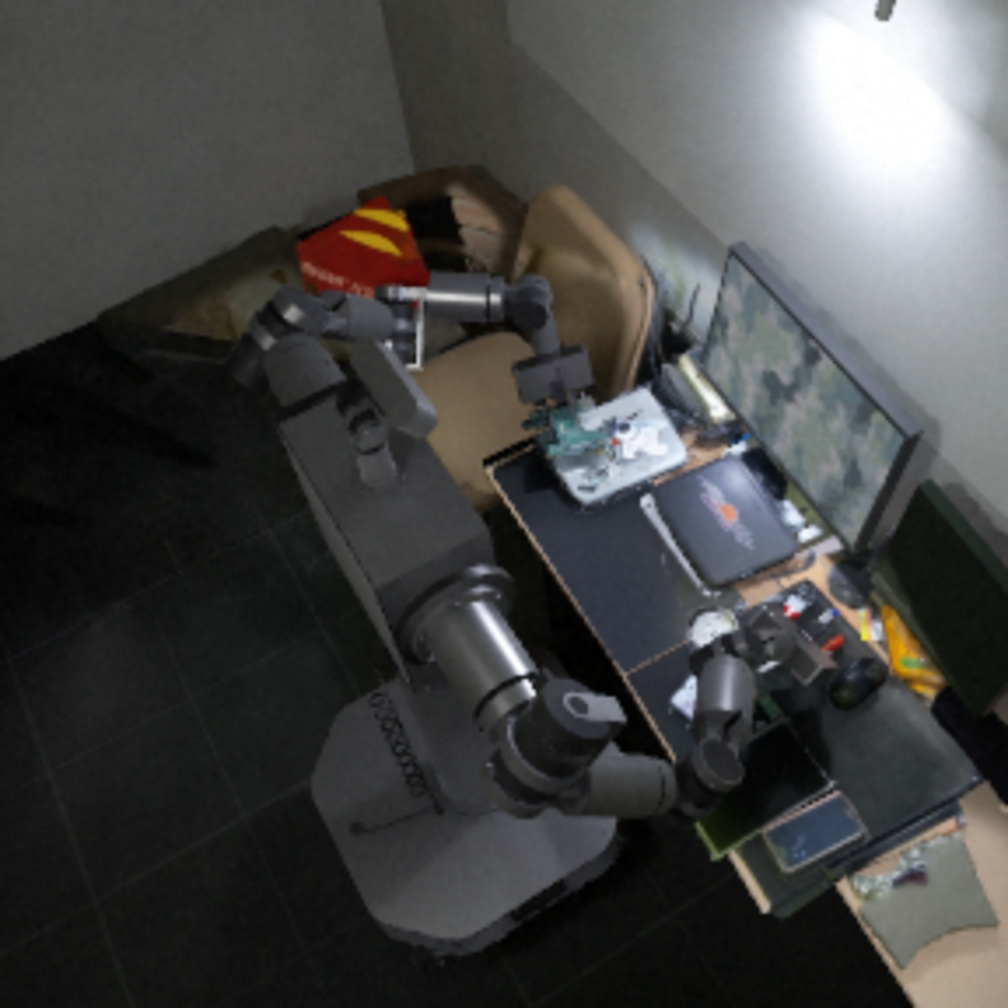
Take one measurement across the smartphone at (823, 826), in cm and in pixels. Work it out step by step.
Actual span ~ 15.4 cm
Edge pixels: (774, 854), (853, 810)
Apparent span = sqrt((853 - 774)**2 + (854 - 810)**2) = 90 px
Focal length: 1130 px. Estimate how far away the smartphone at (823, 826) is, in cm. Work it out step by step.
Distance = focal length * actual span / apparent span = 1130 * 15.4 / 90 = 193.4 cm
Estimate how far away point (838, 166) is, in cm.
181.2
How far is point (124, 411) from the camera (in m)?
3.456
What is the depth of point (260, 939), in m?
2.540
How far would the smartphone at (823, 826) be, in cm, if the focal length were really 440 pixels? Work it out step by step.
Distance = focal length * actual span / apparent span = 440 * 15.4 / 90 = 75.3 cm
